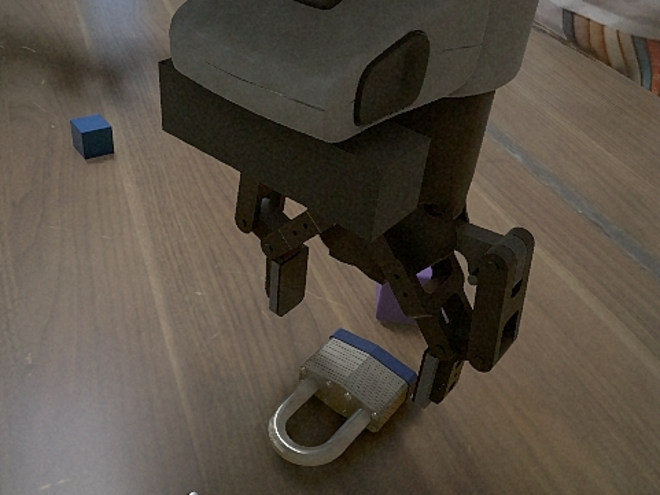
Query: Quick one: depth of the surface at (297,432)?
a) 102.6 centimetres b) 60.7 centimetres c) 173.4 centimetres d) 35.9 centimetres
Result: d)
Query: Distance of the small blue cube at pixel (100,141) from the lens?
a) 55.0 centimetres b) 83.5 centimetres c) 126.9 centimetres d) 192.8 centimetres
Result: a)
Query: What's the depth of the surface at (52,343) in this frame?
a) 78.4 centimetres b) 39.2 centimetres
Result: b)
Query: Depth reading at the surface at (491,81)?
a) 92.4 centimetres b) 10.9 centimetres c) 45.4 centimetres d) 22.3 centimetres
Result: d)
